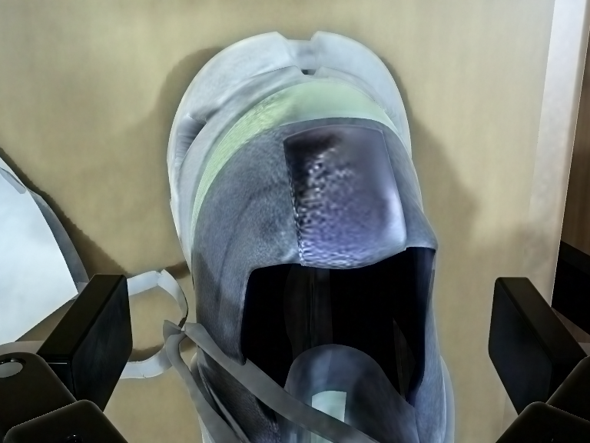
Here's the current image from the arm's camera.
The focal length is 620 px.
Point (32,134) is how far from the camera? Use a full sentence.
From the lens, point (32,134) is about 8.8 inches away.
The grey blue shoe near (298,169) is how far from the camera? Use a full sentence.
From the lens, the grey blue shoe near (298,169) is about 5.4 inches away.
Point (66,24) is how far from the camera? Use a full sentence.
From the lens, point (66,24) is about 8.5 inches away.
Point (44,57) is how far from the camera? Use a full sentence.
From the lens, point (44,57) is about 8.6 inches away.
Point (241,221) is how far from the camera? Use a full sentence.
From the lens, point (241,221) is about 6.1 inches away.
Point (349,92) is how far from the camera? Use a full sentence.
From the lens, point (349,92) is about 6.9 inches away.
